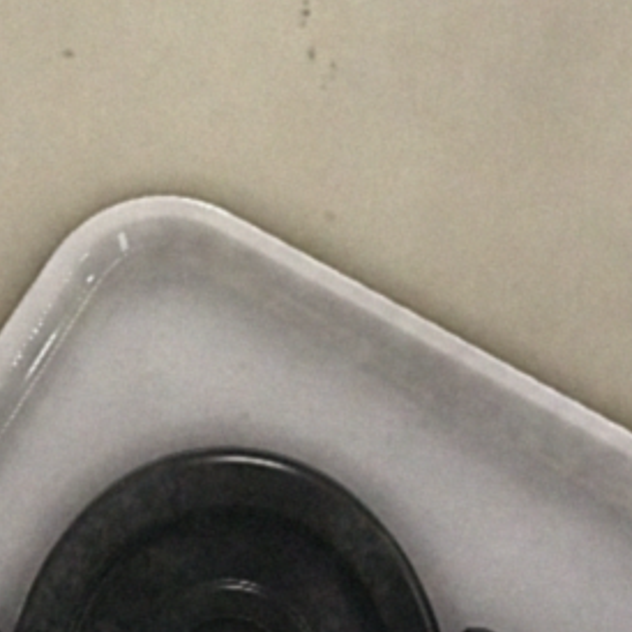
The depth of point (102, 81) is 17.9 cm.
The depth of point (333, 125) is 19.0 cm.
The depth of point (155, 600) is 14.8 cm.
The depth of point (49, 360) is 16.0 cm.
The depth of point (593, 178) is 20.1 cm.
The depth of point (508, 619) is 17.4 cm.
